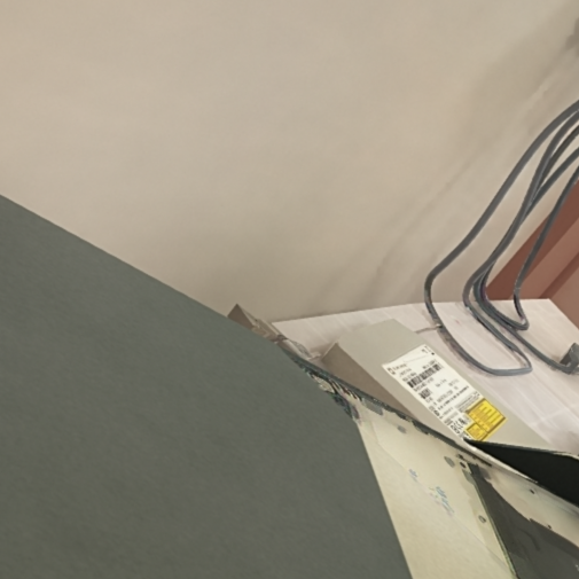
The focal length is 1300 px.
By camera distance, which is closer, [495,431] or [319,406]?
[319,406]

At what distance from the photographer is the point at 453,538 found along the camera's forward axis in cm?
42.6

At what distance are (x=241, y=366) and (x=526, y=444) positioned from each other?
366mm

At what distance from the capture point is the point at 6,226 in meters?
0.402

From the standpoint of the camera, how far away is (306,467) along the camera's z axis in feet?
1.313

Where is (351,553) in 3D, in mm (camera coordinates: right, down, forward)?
(18, 76, 374)

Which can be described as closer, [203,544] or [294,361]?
[203,544]

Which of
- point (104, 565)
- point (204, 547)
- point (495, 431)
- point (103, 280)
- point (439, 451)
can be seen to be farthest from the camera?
point (495, 431)

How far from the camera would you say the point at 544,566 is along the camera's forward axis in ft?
1.492

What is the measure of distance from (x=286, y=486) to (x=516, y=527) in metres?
0.122

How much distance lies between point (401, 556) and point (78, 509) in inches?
4.87

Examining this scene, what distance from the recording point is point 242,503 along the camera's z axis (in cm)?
35.7

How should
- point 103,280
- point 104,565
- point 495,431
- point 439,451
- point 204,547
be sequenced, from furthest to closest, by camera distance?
point 495,431 > point 439,451 > point 103,280 > point 204,547 > point 104,565

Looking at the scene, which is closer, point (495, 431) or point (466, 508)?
point (466, 508)

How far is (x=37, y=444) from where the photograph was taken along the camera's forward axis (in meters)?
0.317

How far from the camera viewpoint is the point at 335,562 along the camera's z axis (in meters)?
0.364

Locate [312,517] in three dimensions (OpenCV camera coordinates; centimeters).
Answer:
(0.7, 6.6, 37.6)

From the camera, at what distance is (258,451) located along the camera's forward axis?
15.30 inches

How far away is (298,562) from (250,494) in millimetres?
25

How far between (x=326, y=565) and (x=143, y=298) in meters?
0.113

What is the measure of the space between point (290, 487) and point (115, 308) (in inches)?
3.10

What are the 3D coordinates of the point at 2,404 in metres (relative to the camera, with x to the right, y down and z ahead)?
(-0.071, 0.029, 0.322)

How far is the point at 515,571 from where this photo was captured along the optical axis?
43.6 cm
